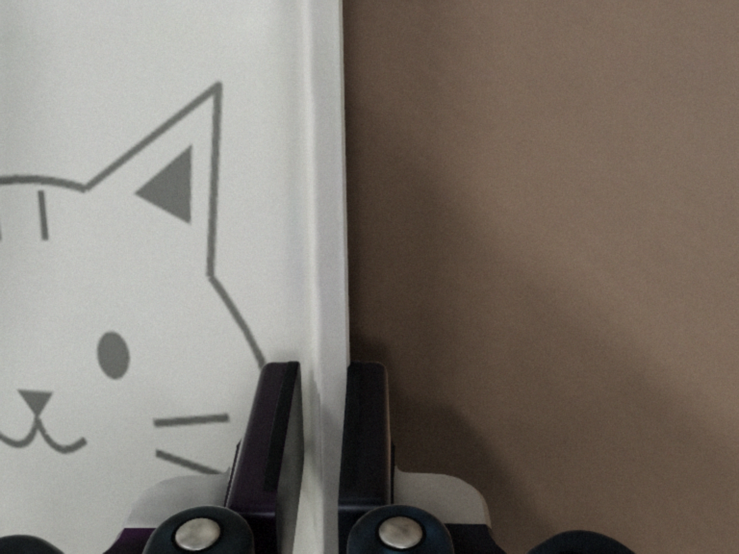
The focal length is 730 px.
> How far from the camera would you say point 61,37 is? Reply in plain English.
Close to 13.8 centimetres.
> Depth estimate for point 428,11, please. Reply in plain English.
13.5 centimetres or so.
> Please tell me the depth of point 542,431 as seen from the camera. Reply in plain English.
Estimated at 13.8 centimetres.
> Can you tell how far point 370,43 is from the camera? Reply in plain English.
About 13.9 centimetres from the camera.
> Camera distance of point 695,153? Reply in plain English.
12.4 centimetres.
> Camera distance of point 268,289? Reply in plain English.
Roughly 13.1 centimetres.
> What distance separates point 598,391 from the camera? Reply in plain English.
13.4 centimetres from the camera.
